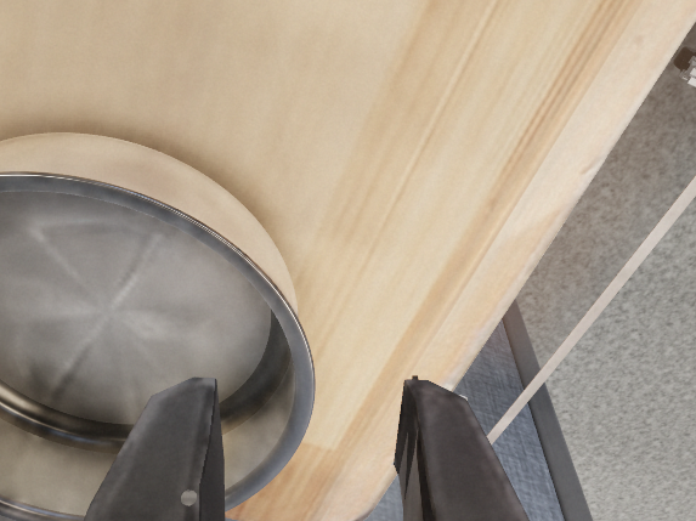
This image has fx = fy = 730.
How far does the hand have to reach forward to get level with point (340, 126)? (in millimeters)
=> 47 millimeters
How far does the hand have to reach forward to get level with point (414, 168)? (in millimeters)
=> 47 millimeters
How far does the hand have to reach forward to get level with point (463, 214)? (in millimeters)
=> 47 millimeters
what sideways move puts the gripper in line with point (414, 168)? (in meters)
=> Right: 0.022 meters
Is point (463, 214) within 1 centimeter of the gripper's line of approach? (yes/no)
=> No
